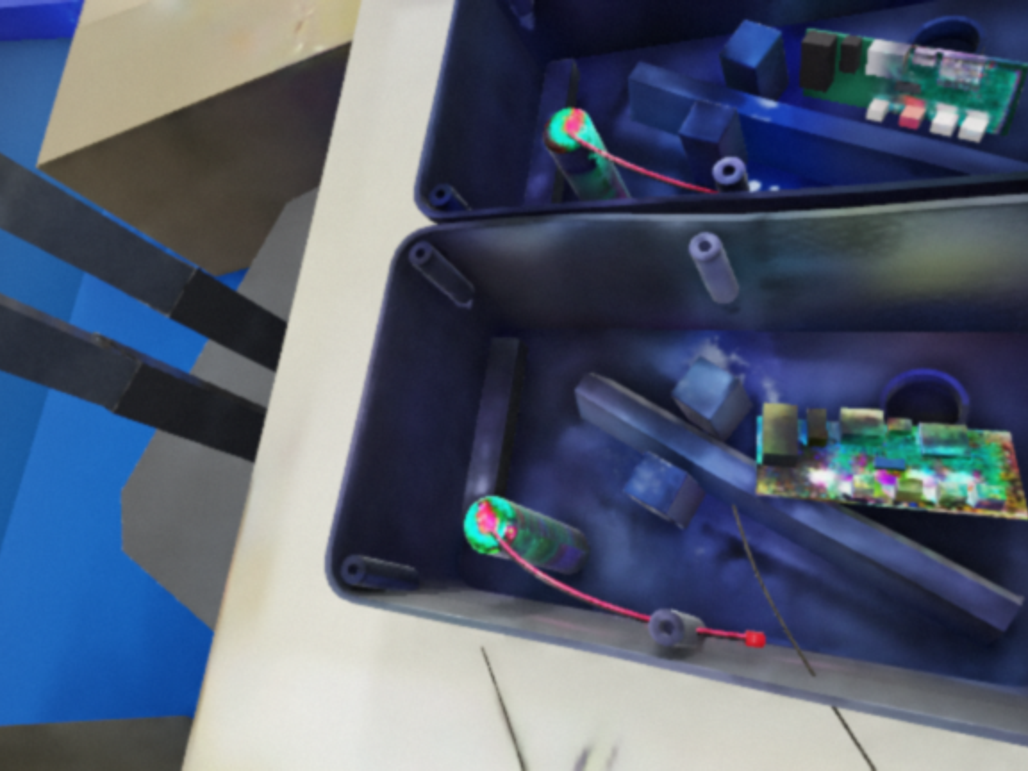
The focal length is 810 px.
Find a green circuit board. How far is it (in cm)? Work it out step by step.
Pixel: (994, 99)
Opposite edges: (904, 126), (917, 44)
Size in the image = √((917 - 904)² + (126 - 44)²) = 83 px
Actual size ≈ 3.2 cm
Distance from the camera = focal length · actual size / size in the image = 810 · 3.2 / 83 = 31.2 cm
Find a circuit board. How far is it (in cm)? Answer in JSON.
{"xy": [927, 480], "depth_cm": 25.9}
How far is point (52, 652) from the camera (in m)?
1.451
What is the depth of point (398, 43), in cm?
47.3
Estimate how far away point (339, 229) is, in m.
0.447
